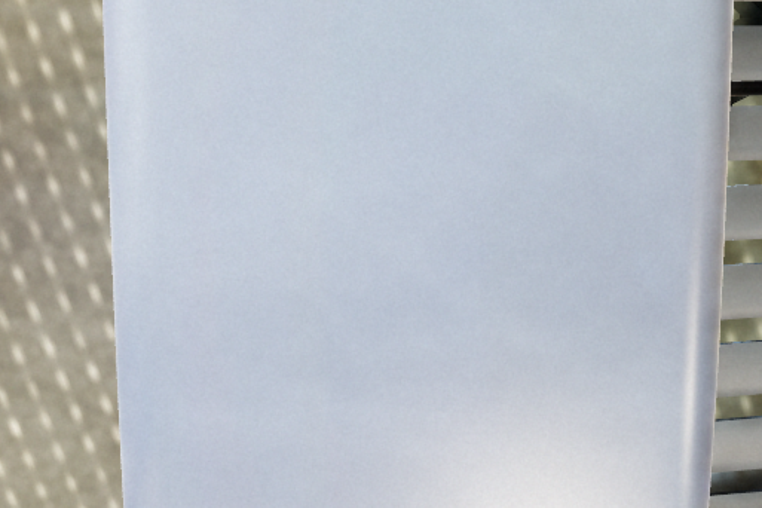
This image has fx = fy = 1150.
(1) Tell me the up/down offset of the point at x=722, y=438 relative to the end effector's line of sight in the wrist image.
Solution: down by 4.2 inches
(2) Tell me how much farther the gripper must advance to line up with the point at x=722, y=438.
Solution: 9.8 inches
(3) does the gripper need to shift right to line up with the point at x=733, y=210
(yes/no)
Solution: yes
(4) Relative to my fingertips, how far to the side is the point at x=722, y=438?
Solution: right by 4.2 inches
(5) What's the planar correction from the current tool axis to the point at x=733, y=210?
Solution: right by 4.2 inches, then down by 1.3 inches
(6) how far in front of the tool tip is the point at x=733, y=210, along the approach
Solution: 10.2 inches
